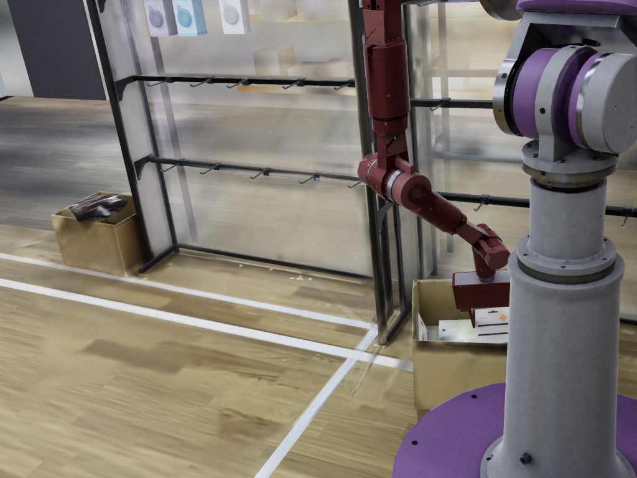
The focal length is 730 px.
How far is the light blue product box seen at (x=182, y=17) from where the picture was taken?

2.30m

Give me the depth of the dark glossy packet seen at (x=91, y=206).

2.78m

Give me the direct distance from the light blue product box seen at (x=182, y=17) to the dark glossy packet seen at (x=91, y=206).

0.86m

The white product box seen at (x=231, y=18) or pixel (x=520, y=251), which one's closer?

pixel (x=520, y=251)

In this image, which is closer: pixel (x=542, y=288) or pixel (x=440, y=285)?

pixel (x=542, y=288)

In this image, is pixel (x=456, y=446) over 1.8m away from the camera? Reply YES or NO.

NO

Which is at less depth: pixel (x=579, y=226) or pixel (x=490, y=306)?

pixel (x=579, y=226)

